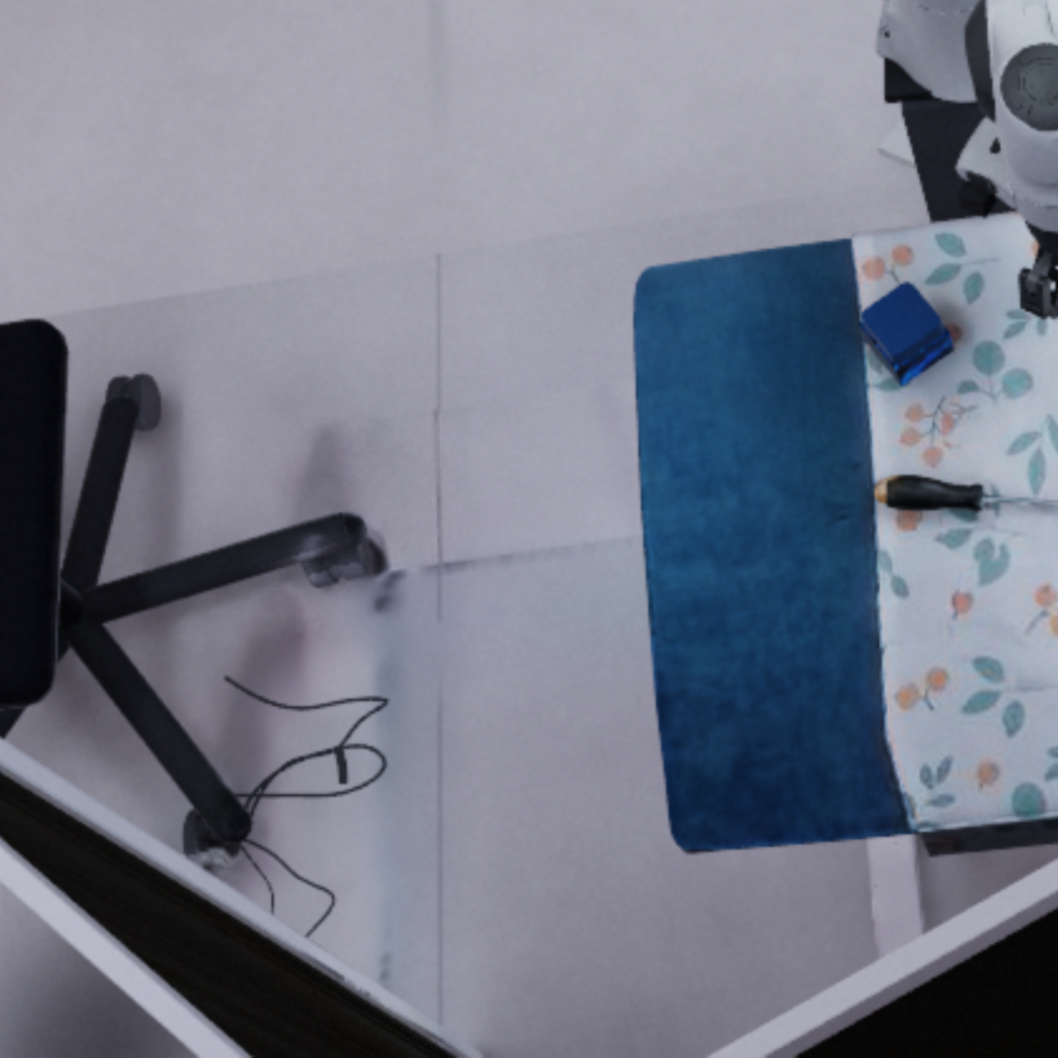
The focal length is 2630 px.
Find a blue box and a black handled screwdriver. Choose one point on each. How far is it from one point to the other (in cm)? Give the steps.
Blue box: at (913, 348), depth ≈ 244.7 cm
Black handled screwdriver: at (923, 498), depth ≈ 240.9 cm
Gap in the image plane ≈ 13.8 cm
Depth gap = 244.7 - 240.9 = 3.8 cm
Straight-line distance = sqrt(gap in the image plane^2 + depth gap^2) = sqrt(13.8^2 + 3.8^2) = 14.3 cm
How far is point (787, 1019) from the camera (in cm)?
125.4
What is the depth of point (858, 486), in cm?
245.8
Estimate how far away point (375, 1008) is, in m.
2.618
